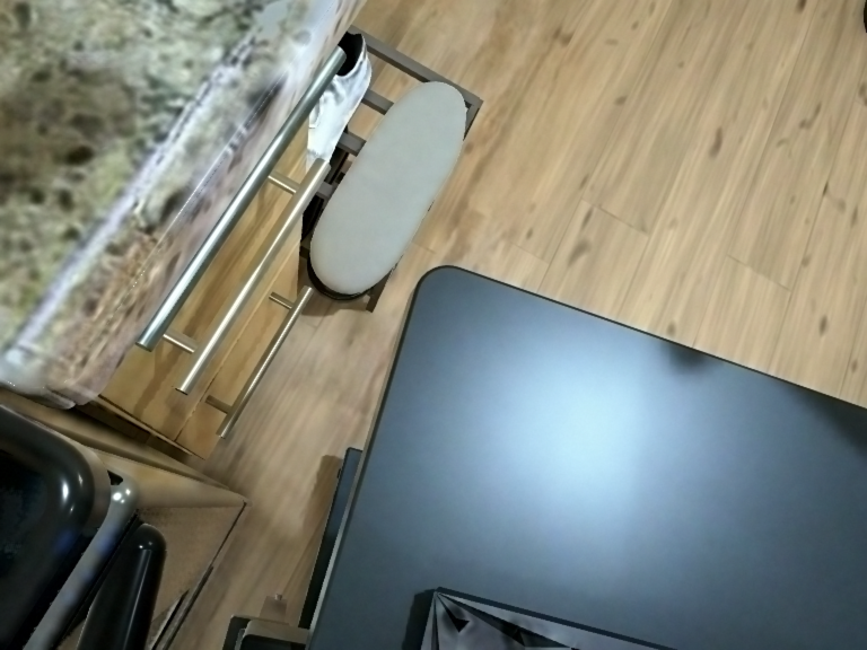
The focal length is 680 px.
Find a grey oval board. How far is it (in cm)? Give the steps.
Position in the image: (386, 174)
Opposite edges: (352, 164), (428, 209)
Size in pixels = sqrt((428 - 352)^2 + (209 - 164)^2) = 88 px
Physical size: about 10.4 cm
Distance from the camera = focal length * physical size / size in pixels = 680 * 10.4 / 88 = 80.4 cm
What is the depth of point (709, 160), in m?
1.36
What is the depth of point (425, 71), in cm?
88.6
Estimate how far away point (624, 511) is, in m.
0.31
